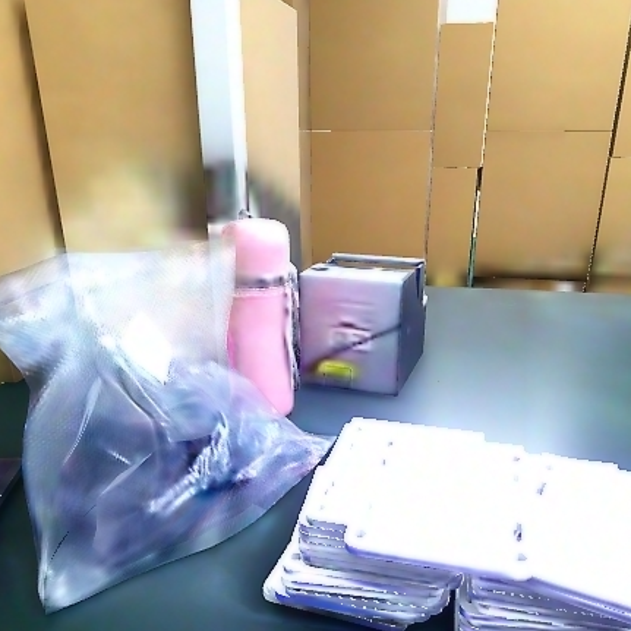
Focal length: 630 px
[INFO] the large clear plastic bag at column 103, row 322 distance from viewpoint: 48 cm
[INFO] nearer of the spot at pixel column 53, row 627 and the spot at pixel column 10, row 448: the spot at pixel column 53, row 627
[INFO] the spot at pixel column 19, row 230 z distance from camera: 82 cm
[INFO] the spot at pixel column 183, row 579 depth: 45 cm
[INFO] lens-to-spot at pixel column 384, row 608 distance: 38 cm
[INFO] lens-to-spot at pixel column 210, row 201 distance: 76 cm
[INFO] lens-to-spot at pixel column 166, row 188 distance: 82 cm
